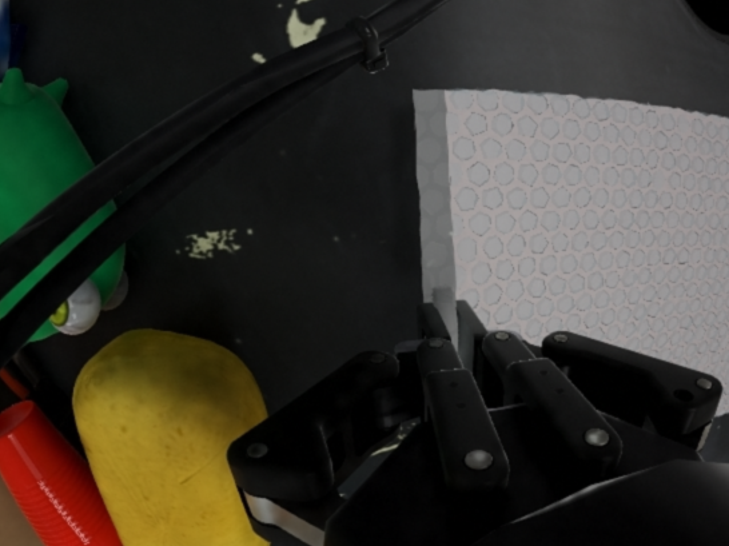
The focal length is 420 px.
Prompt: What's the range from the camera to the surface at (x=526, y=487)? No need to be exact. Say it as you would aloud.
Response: seven centimetres

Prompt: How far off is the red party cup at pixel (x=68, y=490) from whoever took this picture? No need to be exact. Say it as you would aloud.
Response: eighteen centimetres

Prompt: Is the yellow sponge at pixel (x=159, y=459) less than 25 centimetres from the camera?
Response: yes

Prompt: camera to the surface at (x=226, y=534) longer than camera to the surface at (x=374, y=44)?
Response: yes

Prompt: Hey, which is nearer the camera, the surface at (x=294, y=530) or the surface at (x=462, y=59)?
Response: the surface at (x=294, y=530)

